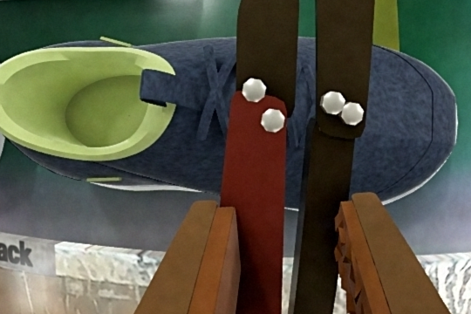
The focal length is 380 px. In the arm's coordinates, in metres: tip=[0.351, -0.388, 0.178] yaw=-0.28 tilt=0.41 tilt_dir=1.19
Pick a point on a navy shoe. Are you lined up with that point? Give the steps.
Navy shoe: pixel (98, 92)
Spot straight below the gripper: (276, 188)
Gap right in the image ≈ -0.105 m
Gap up in the image ≈ 0.060 m
Image right, in the arm's axes = (cos(yaw), sin(yaw)) = (cos(-0.28), sin(-0.28)) = (0.961, -0.276)
Image up, in the arm's axes = (-sin(yaw), cos(yaw)) = (0.276, 0.961)
Move = gap right × image right + gap up × image up = -0.105 × (0.961, -0.276) + 0.060 × (0.276, 0.961) = (-0.084, 0.087) m
Target = tip + move = (0.351, -0.388) + (-0.084, 0.087) = (0.267, -0.301) m
Length of the move = √((-0.084)² + 0.087²) = 0.121 m
Lined up (within 0.02 m)? 0.121 ≥ 0.02, so no
